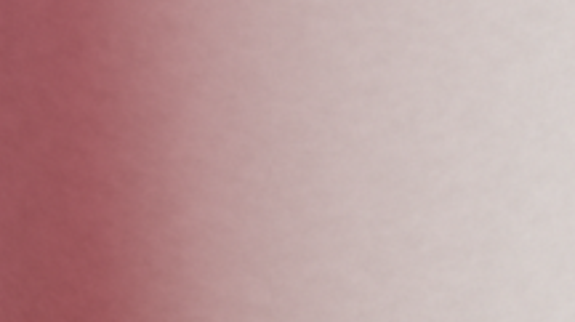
- What is the distance between the spot at pixel (129, 206) and the spot at pixel (483, 184), measured point to point in cm? No need to be exact. Say it as you would aloud.
- Five centimetres.
- I'd like the distance from the camera to the spot at pixel (483, 184). Answer in cm. No need to be exact. Say it as you would aloud.
- Twenty-eight centimetres.
- Is the spot at pixel (70, 235) less than 20 centimetres away from where the picture was taken?
- No.
- distance from camera to the spot at pixel (509, 78) in cm? No need to be exact. Say it as you would aloud.
- Twenty-seven centimetres.
- I want to know how far the spot at pixel (129, 206) is from the camera. Answer in cm. No need to be exact. Say it as you would aloud.
- Twenty-eight centimetres.
- please estimate depth for the spot at pixel (216, 166)
Answer in cm. No need to be exact. Say it as you would aloud.
- Twenty-seven centimetres.
- How far does the spot at pixel (528, 267) lie from the point of view of this shot in cm? No need to be exact. Say it as you would aloud.
- Twenty-nine centimetres.
- How far back from the lens is the spot at pixel (97, 248) in cm? No need to be exact. Say it as you would aloud.
- Twenty-nine centimetres.
